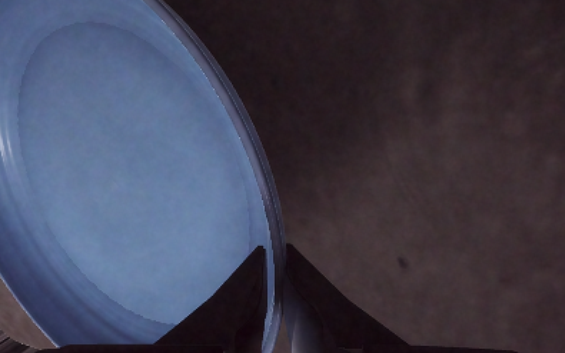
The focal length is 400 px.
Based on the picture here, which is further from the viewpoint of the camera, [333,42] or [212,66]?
[333,42]

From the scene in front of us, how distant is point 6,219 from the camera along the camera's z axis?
0.217 m

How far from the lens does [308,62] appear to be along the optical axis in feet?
0.624

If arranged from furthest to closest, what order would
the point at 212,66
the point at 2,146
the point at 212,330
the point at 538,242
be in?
the point at 2,146 > the point at 538,242 > the point at 212,66 > the point at 212,330

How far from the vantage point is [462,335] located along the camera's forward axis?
203mm

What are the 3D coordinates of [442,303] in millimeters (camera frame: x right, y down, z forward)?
(78, 62, 202)

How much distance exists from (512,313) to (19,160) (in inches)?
10.12

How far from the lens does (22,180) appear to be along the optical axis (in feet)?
0.699

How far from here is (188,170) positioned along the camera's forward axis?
0.507ft

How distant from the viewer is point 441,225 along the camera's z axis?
18.9cm

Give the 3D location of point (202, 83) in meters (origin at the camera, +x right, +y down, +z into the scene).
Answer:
(-0.027, -0.032, 0.135)

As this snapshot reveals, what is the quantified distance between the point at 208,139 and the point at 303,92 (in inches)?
2.73

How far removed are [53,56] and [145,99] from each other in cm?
5.4

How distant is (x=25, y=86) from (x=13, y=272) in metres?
0.106

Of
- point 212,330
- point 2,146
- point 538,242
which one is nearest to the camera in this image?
point 212,330

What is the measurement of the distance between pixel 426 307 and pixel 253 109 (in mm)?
134

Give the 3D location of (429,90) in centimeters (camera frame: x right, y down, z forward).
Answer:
(6.0, -3.5, 17.1)

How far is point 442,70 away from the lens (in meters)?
0.166

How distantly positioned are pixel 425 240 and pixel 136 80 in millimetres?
147

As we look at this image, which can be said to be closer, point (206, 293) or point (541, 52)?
point (541, 52)

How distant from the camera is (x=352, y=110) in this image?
0.189 meters

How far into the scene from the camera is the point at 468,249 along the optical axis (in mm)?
187

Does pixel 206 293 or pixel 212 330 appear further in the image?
pixel 206 293
